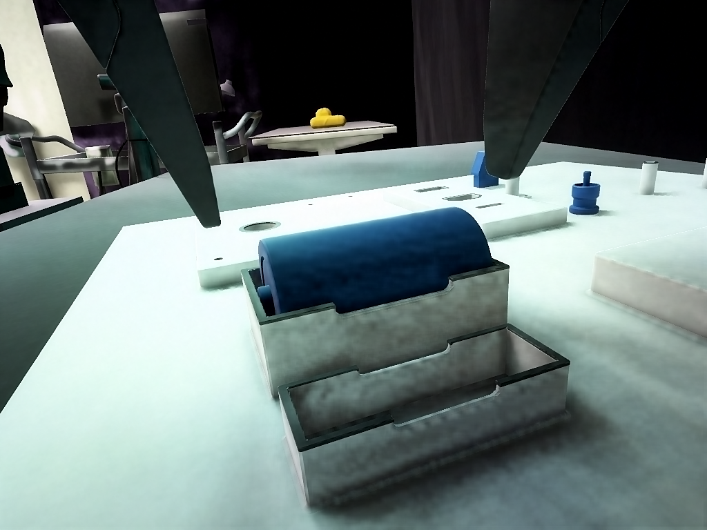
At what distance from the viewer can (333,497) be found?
73 mm

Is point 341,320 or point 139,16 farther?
point 341,320

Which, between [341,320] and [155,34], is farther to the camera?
[341,320]

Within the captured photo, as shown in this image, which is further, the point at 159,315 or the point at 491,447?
the point at 159,315

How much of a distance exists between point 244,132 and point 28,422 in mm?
1793

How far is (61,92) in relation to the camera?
1486 mm

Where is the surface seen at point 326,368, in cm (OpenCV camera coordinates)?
(-0.6, 2.5, 10.3)

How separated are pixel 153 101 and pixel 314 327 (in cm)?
5.5

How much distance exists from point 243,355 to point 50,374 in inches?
2.10

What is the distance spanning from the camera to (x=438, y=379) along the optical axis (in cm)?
9.5

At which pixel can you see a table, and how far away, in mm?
[358, 129], 1710 mm

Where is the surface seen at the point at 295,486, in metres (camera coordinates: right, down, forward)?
(-0.010, 0.039, 0.076)

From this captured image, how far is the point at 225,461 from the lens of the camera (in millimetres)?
83

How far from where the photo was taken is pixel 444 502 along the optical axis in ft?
0.232

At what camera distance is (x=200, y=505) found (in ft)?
0.243

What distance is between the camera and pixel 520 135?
0.361 ft

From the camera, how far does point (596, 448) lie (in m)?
0.079

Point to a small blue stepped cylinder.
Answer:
[583,198]

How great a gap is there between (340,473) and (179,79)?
72mm
